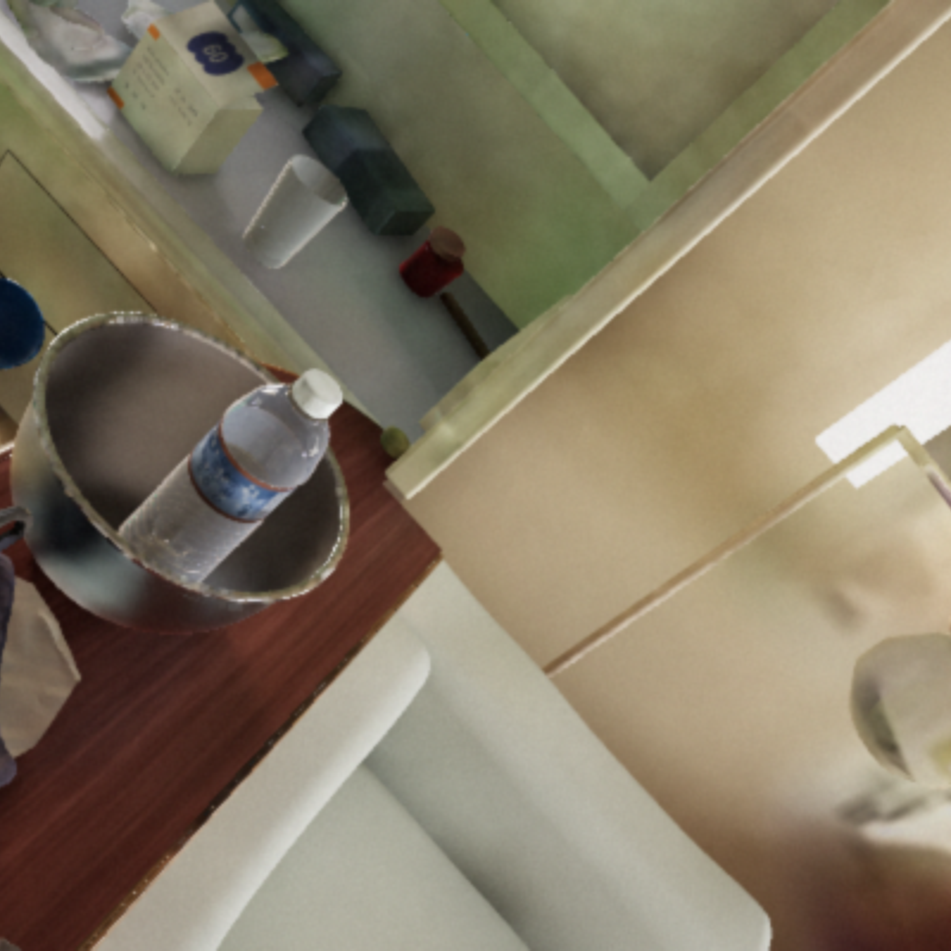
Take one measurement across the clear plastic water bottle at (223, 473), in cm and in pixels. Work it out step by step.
True size ≈ 5.9 cm
Edge pixels: (197, 447), (266, 515)
Apparent size = sqrt((266 - 197)^2 + (515 - 447)^2) = 97 px
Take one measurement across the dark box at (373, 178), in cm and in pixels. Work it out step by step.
True size ≈ 22.3 cm
Edge pixels: (322, 105), (413, 234)
Apparent size = sqrt((413 - 322)^2 + (234 - 105)^2) = 158 px
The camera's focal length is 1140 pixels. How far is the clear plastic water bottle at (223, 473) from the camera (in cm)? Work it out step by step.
Depth = focal length * true size / apparent size = 1140 * 5.9 / 97 = 69.3 cm
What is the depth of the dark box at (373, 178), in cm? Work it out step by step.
Depth = focal length * true size / apparent size = 1140 * 22.3 / 158 = 160.9 cm
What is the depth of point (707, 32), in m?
1.264
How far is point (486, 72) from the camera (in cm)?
166.1
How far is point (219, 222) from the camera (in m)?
1.396
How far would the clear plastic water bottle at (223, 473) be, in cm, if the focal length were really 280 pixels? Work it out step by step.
Depth = focal length * true size / apparent size = 280 * 5.9 / 97 = 17.0 cm
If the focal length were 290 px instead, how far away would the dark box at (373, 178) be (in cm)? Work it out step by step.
Depth = focal length * true size / apparent size = 290 * 22.3 / 158 = 40.9 cm
